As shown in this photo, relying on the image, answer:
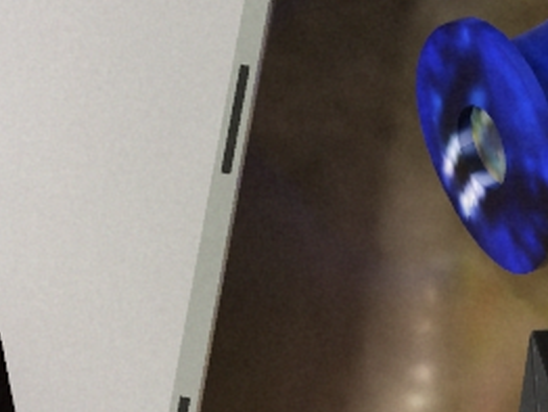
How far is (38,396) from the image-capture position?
19.6 cm

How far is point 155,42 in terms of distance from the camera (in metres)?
0.207

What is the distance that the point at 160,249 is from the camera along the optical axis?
7.89 inches

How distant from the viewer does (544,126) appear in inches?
8.28

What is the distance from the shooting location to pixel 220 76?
0.675 ft

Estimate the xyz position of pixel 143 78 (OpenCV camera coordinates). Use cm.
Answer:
(-1.9, -1.8, 20.6)

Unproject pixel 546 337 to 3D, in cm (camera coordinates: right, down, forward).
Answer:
(2.2, 1.1, 11.9)

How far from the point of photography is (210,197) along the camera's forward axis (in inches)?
7.96

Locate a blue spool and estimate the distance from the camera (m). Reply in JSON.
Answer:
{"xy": [538, 136], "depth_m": 0.213}

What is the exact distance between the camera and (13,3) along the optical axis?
0.208 metres

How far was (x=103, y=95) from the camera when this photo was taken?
0.205 meters
